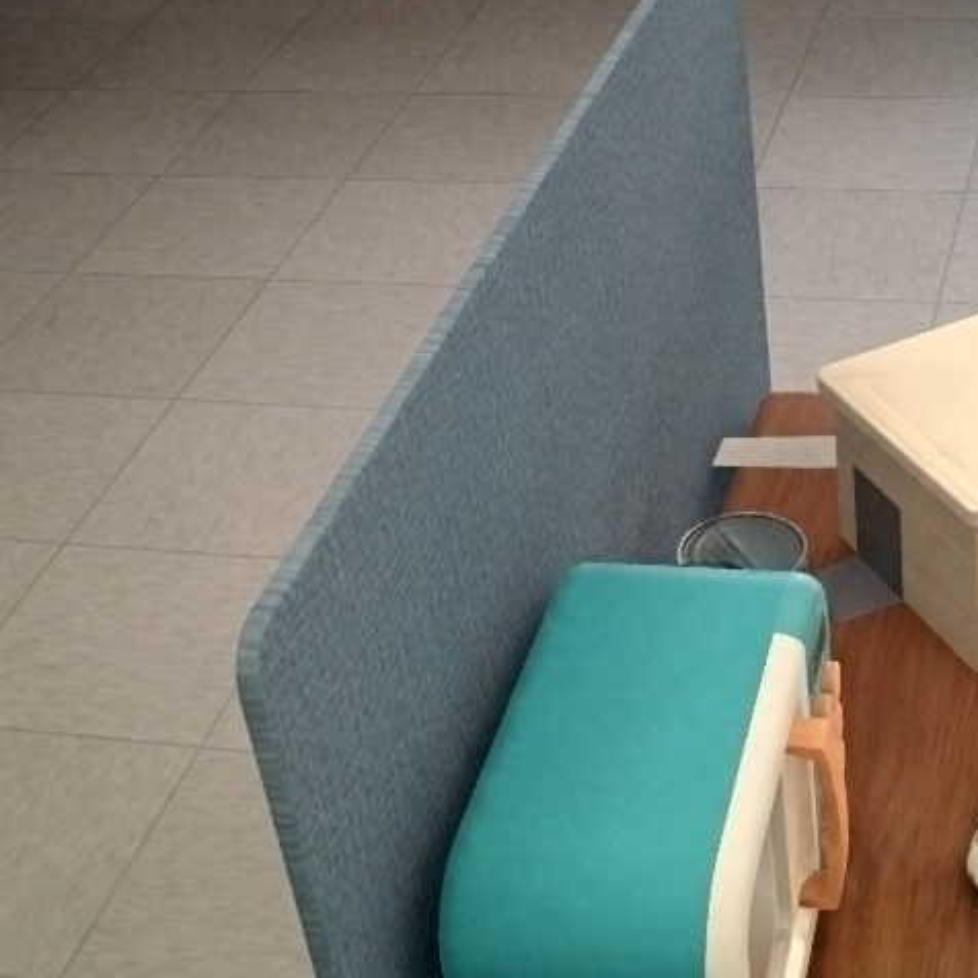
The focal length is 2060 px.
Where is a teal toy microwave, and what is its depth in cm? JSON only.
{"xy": [699, 804], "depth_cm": 71.3}
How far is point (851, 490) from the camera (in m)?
1.055
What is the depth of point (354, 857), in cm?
67.9
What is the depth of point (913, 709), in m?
0.971
